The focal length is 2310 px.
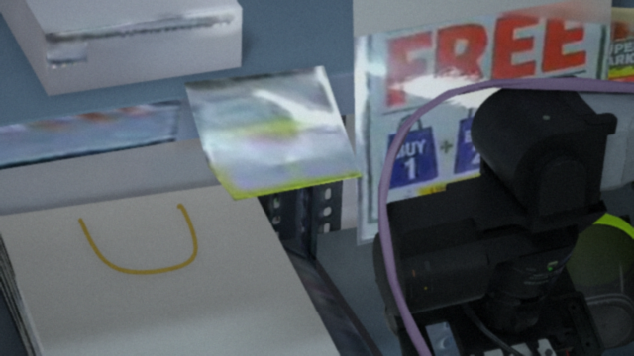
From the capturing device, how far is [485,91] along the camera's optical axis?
5.506 feet

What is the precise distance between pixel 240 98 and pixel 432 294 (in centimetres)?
22.7

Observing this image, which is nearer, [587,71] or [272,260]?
[587,71]

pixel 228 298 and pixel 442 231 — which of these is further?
pixel 228 298

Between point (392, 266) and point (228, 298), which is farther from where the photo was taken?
point (228, 298)

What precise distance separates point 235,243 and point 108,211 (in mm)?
123

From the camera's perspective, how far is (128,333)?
76.52 inches

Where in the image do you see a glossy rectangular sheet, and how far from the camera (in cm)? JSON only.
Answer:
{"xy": [281, 109], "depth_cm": 162.8}

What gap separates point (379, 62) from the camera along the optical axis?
1628 mm

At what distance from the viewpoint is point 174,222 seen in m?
2.080

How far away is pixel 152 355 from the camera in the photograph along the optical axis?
6.304 feet

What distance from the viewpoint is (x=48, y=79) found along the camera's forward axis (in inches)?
62.62

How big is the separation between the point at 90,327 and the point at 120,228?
0.144m

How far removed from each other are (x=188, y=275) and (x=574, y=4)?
501mm

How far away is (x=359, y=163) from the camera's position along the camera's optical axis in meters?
1.665

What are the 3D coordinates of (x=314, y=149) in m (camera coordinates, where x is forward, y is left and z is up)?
(1.648, 0.002, 0.020)

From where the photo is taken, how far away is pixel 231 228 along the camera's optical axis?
81.72 inches

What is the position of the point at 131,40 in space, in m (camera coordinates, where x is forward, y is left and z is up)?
(1.599, 0.128, 0.095)
